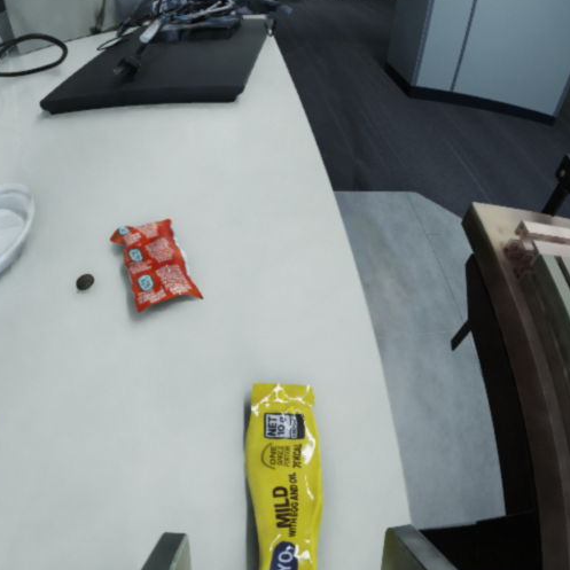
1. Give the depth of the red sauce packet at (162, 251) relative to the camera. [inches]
Roughly 7.6 in.
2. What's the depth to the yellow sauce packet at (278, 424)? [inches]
I'd say 5.7 in.
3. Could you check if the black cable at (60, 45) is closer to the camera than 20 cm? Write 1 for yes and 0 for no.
0
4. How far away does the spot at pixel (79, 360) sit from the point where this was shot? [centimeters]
Close to 16.1 cm.
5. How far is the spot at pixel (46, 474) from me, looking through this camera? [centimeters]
Approximately 12.5 cm.
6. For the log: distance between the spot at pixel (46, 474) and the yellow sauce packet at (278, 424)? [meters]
Roughly 0.108 m in a straight line.
